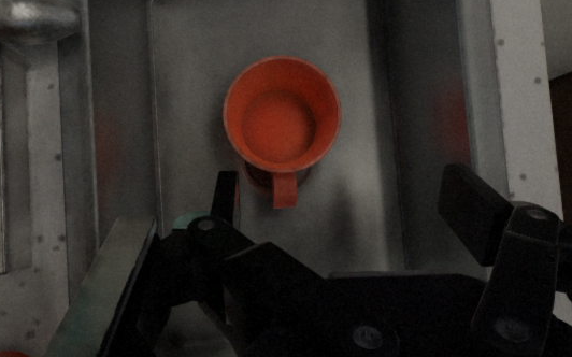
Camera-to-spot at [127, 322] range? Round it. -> about 8 centimetres
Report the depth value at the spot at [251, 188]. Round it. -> about 24 centimetres
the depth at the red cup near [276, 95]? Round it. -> about 24 centimetres
